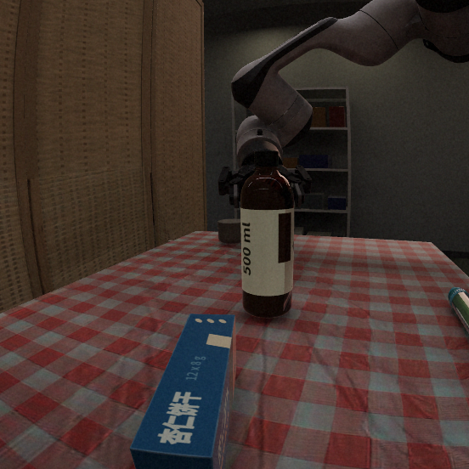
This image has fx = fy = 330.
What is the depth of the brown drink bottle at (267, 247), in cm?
39.3
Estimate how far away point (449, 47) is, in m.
0.426
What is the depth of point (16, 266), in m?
0.639
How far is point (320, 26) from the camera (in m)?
0.488
